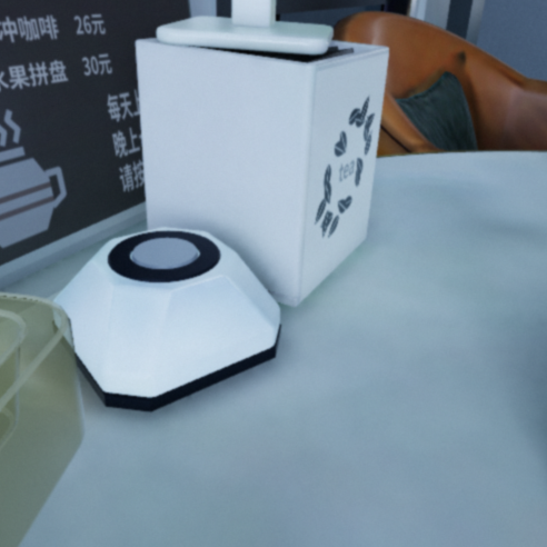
(1) Please tell me the depth of the white call button at (189,284) as seen from the camera. In m, please. Leave out the unit.
Solution: 0.158
(2) From the camera's point of view, which is nearer: the point at (141,348) or the point at (119,246)?
Solution: point at (141,348)
(3) Please compare the point at (429,128) and the point at (128,405) and say which is nearer to the camera.
Solution: point at (128,405)
(4) Camera distance of the white jar lid at (256,20)? In m, please. Leave out the unit.
Solution: 0.195
(5) Based on this photo, what's the distance between the white jar lid at (256,20) and the white call button at (189,284)? In m, please. Leave out the unit.
Solution: 0.101
(6) I want to know how far the point at (100,386) is from the camera. In m, please. Leave out the unit.
Solution: 0.156
(7) I want to know how far the point at (290,163) is from the camera. In m, please. Leave out the unit.
Solution: 0.177
